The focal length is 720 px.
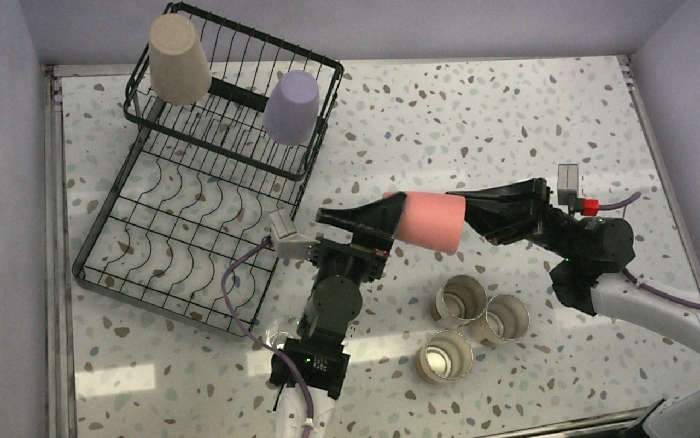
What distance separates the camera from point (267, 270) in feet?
3.83

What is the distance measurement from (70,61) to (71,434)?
64.0 cm

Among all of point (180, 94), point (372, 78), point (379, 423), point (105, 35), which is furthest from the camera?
point (372, 78)

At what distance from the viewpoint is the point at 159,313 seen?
1101 mm

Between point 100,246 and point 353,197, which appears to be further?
point 353,197

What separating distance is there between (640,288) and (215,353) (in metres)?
0.63

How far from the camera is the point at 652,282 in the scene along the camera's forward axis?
0.94 m

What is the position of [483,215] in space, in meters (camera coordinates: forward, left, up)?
(0.969, -0.179, 0.004)

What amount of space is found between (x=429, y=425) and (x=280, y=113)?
0.55 metres

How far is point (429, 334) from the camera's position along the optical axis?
3.975 feet

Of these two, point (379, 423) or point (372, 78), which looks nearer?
point (379, 423)

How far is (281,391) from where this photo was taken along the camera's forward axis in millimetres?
823

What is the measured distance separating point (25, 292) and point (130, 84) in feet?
1.10

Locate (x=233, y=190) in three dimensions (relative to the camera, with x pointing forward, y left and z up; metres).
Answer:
(1.237, 0.200, 0.049)

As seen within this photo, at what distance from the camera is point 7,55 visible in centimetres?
100.8

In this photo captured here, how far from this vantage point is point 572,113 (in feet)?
4.74

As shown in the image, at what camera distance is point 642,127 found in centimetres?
149.6
